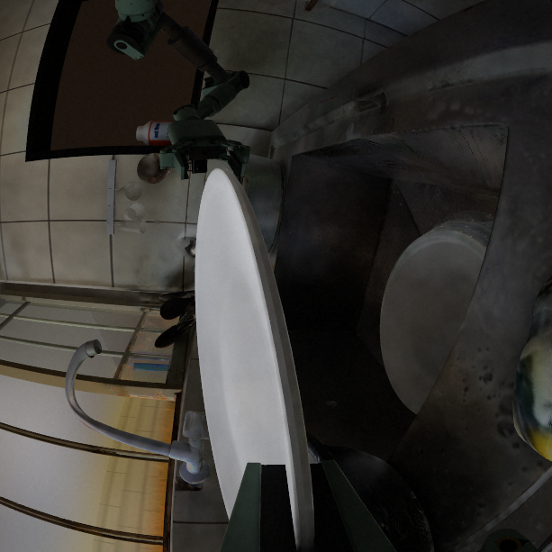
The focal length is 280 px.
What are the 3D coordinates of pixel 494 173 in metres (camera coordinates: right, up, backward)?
(0.262, 0.127, -0.255)

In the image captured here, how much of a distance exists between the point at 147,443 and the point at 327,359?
0.508 m

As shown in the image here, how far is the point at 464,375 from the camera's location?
0.155m

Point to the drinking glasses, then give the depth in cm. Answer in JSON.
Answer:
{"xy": [129, 225], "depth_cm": 87.3}

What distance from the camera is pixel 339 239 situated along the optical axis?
777mm

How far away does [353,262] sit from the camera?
2.657ft

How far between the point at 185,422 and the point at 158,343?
1.678 feet

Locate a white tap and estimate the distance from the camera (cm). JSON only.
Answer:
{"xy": [194, 447], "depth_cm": 35.0}

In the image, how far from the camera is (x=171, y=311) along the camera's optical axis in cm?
100.1

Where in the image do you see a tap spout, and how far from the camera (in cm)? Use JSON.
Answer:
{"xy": [80, 353], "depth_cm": 31.4}

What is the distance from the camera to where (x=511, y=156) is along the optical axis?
4.86 inches

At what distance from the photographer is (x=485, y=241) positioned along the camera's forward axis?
0.283 meters

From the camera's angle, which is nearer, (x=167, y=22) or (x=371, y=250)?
(x=167, y=22)

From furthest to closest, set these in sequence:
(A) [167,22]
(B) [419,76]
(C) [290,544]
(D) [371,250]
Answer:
(D) [371,250] → (A) [167,22] → (B) [419,76] → (C) [290,544]

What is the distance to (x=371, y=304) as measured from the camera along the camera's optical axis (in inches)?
32.46

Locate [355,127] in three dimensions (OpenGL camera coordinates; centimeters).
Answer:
(10.8, 20.2, -34.0)

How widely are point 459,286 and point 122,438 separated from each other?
1.735ft

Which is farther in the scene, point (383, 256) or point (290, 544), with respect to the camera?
point (383, 256)

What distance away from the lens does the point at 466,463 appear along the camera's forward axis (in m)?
0.130

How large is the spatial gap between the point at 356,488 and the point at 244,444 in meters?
0.089
